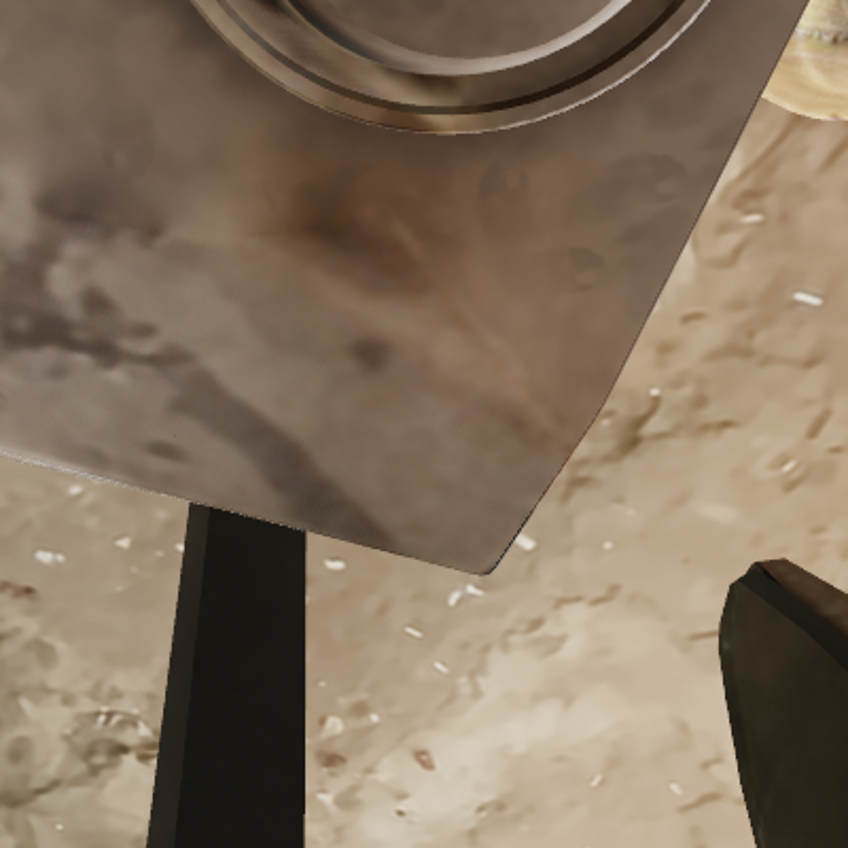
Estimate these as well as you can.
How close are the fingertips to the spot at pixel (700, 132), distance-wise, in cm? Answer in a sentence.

The spot at pixel (700, 132) sits 20.3 cm from the gripper's fingertips.

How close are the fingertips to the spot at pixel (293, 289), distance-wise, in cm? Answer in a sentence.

The spot at pixel (293, 289) sits 19.5 cm from the gripper's fingertips.

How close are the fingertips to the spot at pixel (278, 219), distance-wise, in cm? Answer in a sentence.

The spot at pixel (278, 219) sits 19.1 cm from the gripper's fingertips.

